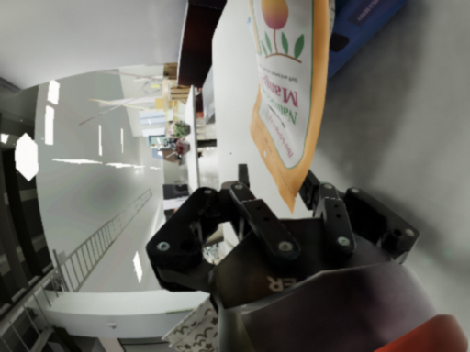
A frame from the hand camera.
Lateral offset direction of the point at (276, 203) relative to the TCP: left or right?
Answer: Right
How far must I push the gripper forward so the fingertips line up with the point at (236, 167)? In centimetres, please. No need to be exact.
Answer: 27 cm
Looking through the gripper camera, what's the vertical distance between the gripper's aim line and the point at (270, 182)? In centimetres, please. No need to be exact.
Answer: Down: 7 cm
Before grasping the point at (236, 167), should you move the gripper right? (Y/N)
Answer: N
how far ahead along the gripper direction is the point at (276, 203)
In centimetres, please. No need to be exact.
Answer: 9 cm
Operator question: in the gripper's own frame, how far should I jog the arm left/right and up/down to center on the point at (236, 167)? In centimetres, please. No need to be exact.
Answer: Left: 3 cm, down: 11 cm
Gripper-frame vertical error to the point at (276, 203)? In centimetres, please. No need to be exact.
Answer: Down: 9 cm
